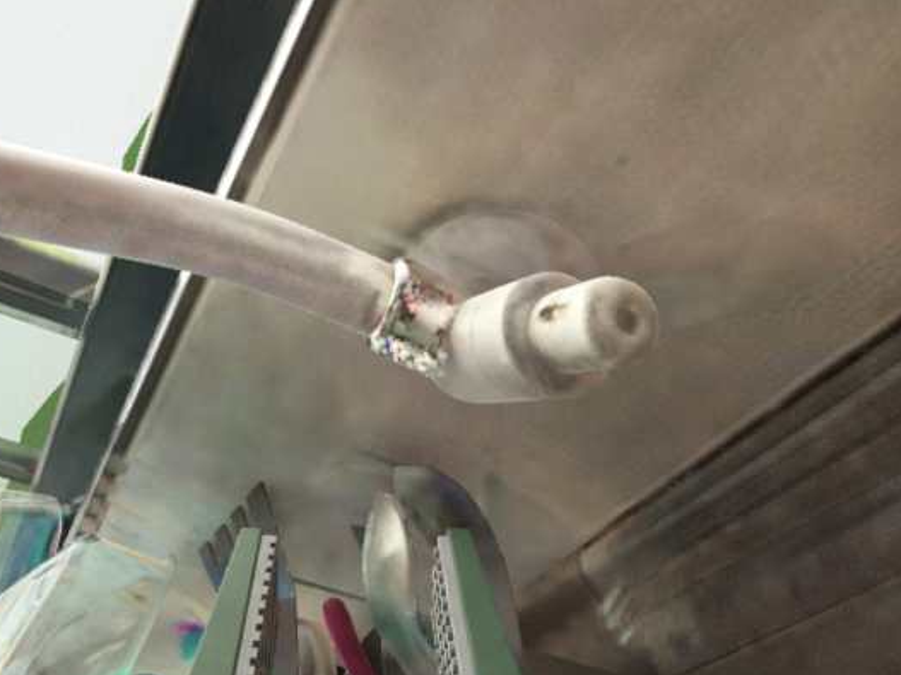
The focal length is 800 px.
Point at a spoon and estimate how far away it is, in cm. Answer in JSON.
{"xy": [382, 557], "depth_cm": 24.7}
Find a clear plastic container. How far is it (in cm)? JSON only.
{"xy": [72, 662], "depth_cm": 32.0}
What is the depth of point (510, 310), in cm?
16.7
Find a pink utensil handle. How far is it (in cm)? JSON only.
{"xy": [341, 619], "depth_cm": 30.9}
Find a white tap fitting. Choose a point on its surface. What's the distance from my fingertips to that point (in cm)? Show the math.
Where the fingertips would meet: at (355, 581), depth: about 17.3 cm
White tap fitting: at (604, 332), depth: about 14.8 cm
Forward = object depth - fingertip depth = 14.8 - 17.3 = -2.5 cm
Right of the fingertips: about 4.6 cm
Down from the fingertips: about -5.5 cm
Distance = sqrt(forward^2 + right^2 + down^2) = sqrt((-2.5)^2 + 4.6^2 + (-5.5)^2) = 7.6 cm
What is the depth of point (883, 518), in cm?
25.1
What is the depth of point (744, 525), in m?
0.294
